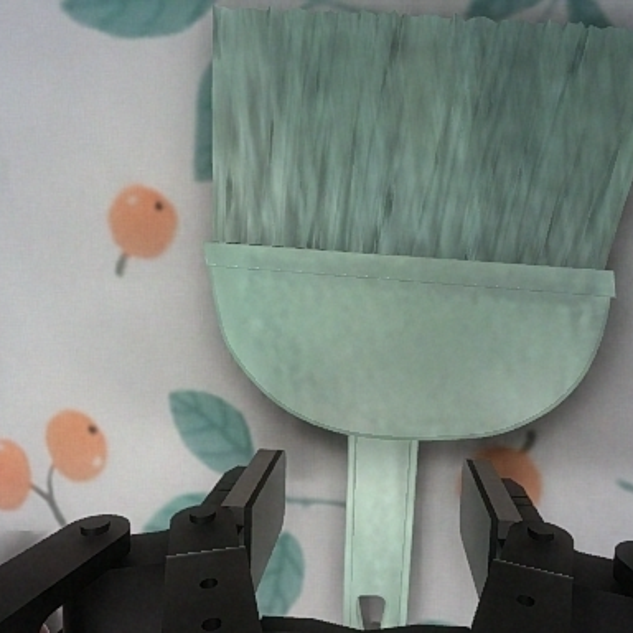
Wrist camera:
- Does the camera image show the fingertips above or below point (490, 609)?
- above
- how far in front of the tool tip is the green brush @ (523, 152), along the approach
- 0.7 cm
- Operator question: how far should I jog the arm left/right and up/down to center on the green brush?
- 3.9 cm to the right / 9.0 cm up
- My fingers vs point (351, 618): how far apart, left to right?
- 0.6 cm to the left
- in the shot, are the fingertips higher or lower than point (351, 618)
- higher
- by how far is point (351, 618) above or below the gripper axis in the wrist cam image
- 4.3 cm down
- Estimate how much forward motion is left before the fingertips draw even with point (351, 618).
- 1.0 cm
